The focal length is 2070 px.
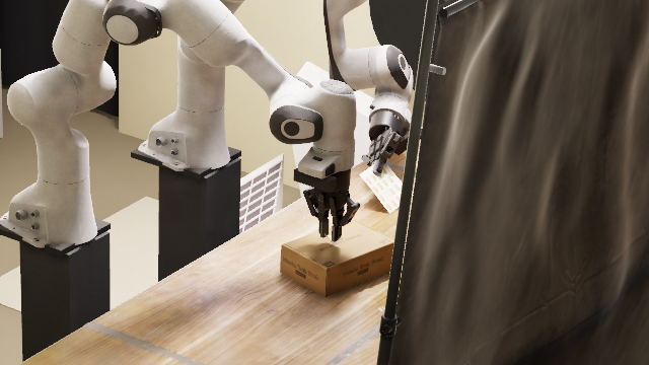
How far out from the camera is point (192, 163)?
4.862 meters

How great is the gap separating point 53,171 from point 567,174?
110.5cm

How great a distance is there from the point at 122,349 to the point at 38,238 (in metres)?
0.499

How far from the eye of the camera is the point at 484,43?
3.583 m

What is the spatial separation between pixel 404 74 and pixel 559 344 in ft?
2.874

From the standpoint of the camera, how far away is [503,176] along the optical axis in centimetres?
383.4

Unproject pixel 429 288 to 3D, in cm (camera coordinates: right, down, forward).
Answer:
(18.5, 18.7, 365.8)

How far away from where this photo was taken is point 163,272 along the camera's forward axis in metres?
5.029

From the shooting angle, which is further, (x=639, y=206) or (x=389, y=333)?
(x=639, y=206)

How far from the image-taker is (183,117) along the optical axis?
15.903 feet

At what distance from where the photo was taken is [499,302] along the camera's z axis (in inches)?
157.39

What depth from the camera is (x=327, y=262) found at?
4.328m

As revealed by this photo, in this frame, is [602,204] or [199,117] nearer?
[602,204]

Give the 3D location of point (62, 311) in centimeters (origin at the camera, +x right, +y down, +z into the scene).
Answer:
(-57.3, 28.3, 453.7)

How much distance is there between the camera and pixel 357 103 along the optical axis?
5.969 meters

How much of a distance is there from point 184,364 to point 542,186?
780mm

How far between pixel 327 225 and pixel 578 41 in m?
0.726

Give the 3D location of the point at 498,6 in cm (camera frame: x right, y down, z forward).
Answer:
(29.7, -30.0, 353.7)

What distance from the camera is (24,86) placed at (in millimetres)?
4312

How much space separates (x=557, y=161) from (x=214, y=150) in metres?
1.072

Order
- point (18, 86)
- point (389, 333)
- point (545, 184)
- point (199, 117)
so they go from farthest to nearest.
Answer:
point (199, 117) → point (18, 86) → point (545, 184) → point (389, 333)

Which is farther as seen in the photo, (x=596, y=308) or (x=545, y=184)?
(x=596, y=308)

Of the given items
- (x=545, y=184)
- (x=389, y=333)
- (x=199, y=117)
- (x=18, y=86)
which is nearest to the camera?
(x=389, y=333)
